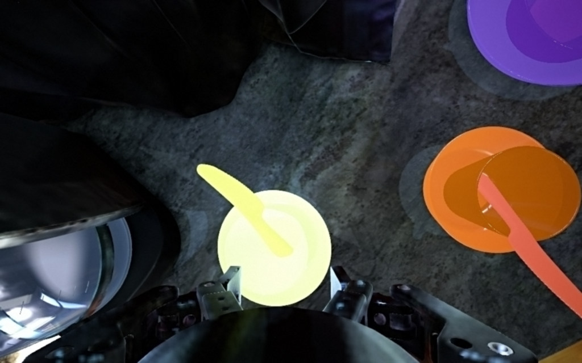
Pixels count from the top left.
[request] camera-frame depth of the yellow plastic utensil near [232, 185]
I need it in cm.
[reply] 19.7 cm from the camera.
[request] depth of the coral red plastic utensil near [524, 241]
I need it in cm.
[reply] 20.0 cm from the camera.
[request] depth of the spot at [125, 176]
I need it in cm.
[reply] 33.0 cm from the camera.
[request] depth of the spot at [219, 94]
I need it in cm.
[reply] 31.5 cm from the camera.
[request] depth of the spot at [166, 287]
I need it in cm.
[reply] 11.8 cm from the camera.
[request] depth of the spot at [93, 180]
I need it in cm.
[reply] 27.1 cm from the camera.
